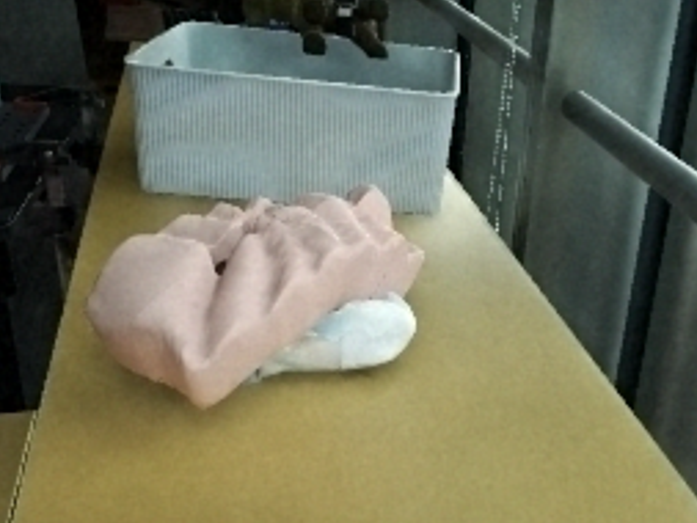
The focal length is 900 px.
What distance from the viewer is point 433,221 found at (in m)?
1.15

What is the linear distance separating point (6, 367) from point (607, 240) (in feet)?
2.74

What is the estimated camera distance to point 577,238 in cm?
113.5

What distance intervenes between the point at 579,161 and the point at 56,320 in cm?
172.6

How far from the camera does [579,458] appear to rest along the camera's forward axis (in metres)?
0.68

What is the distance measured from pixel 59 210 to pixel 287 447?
0.59 m

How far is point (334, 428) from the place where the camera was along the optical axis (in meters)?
0.73

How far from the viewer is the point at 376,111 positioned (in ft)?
3.64

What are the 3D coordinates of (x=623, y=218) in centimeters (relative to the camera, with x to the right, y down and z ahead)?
(36.1, -5.8, 113.2)

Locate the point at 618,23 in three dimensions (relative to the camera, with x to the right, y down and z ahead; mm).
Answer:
(319, -284, 1025)

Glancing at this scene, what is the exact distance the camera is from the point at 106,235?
1070mm

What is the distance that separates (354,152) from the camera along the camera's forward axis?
113.8 centimetres

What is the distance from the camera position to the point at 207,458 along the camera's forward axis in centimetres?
69.6

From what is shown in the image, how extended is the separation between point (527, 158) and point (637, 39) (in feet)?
0.65
